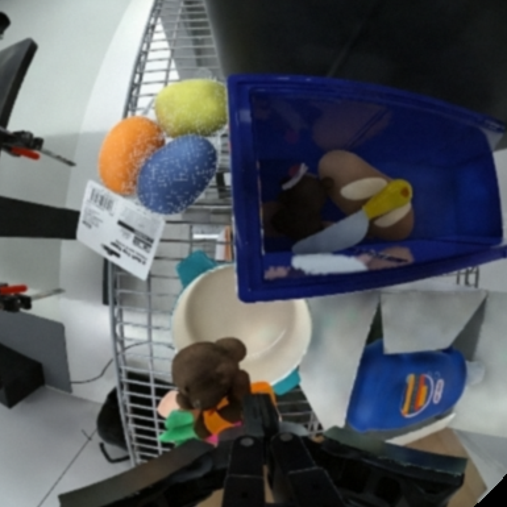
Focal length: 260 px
Input: Which way should the end effector shift to line up with the plush loaf near x=353, y=187, left or right?
Output: right
Input: For alignment with the dark brown plush near x=303, y=204, what lateral step should the arm take (cm)? Leave out the unit. Use signs: + is right.
Output: 5.2
Input: Work out how far left or right the toy knife near x=333, y=236 is from the claw. I need it in cm. Leave out the unit. Count right as positive.
Output: 8.0
Input: In the wrist cam view, is the toy knife near x=333, y=236 up or down from where the gripper points, and by how much (cm)? Leave out the unit. Use signs: + is down.
Output: -9.9
Input: From this vantage point, how far off is the toy knife near x=333, y=236 (cm)? Leave out the unit.
Output: 21.8
Input: Self-check: in my camera frame, up or down to aim at the plush loaf near x=353, y=187?
Output: up
Input: In the hand cam, gripper up or down to aim squarely at the dark brown plush near x=303, y=204?
Output: up
Input: Question for the scene: gripper goes 4.1 cm ahead in its facing direction — is the plush loaf near x=353, y=187 still beyond it?
Output: yes
